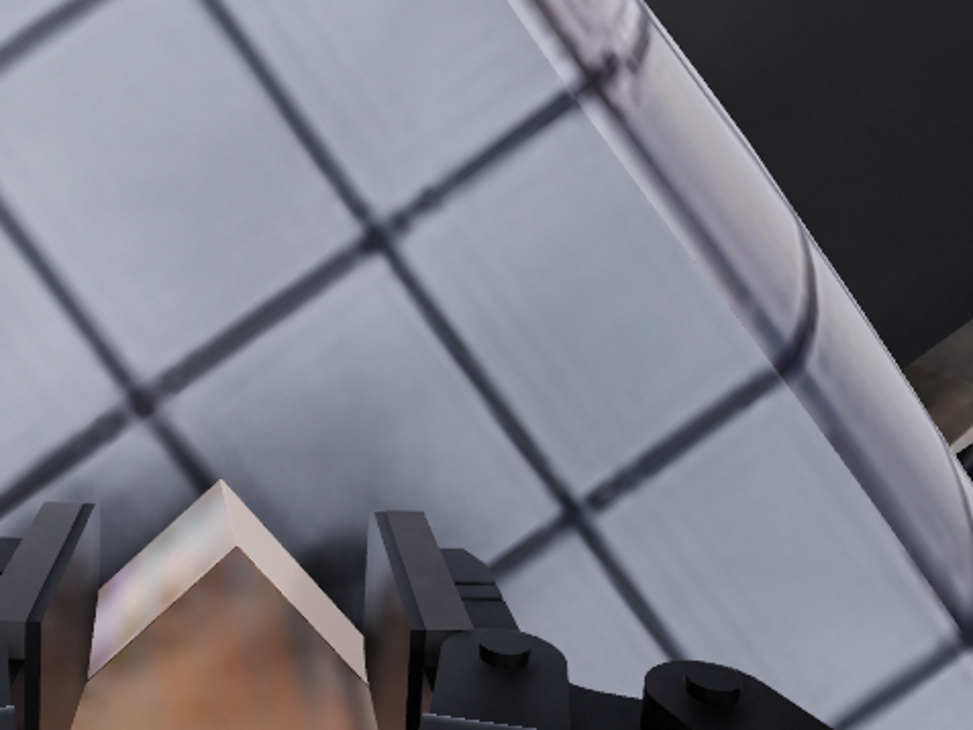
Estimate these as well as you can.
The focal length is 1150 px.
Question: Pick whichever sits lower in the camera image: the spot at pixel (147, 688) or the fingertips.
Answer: The spot at pixel (147, 688).

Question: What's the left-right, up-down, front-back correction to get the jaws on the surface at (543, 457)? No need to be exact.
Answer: Right 4 cm, up 1 cm, forward 1 cm.

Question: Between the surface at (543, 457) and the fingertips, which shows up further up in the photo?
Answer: The surface at (543, 457).

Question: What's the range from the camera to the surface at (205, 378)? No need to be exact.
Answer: Around 16 cm.

